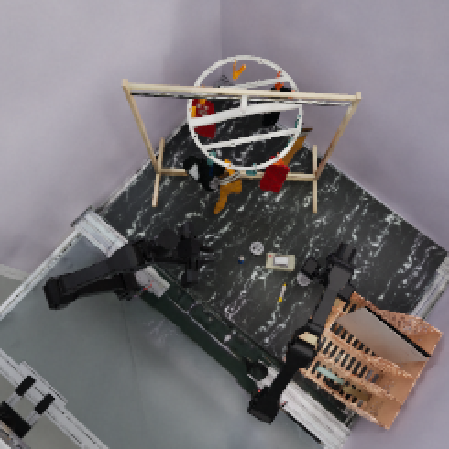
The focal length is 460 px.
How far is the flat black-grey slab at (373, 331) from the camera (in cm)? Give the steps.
Real span ≈ 23.3 cm
Endpoints: (349, 313), (411, 360)
Span in pixels = √((411 − 349)² + (360 − 313)²) = 78 px
Depth = focal length × real span ÷ span in pixels = 460 × 23.3 ÷ 78 = 137.4 cm
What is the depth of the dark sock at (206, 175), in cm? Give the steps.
Real span ≈ 12.0 cm
Endpoints: (183, 166), (219, 180)
Span in pixels = √((219 − 183)² + (180 − 166)²) = 39 px
Depth = focal length × real span ÷ span in pixels = 460 × 12.0 ÷ 39 = 141.5 cm
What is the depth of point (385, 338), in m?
1.415
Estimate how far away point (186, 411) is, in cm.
153.9
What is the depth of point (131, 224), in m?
1.676
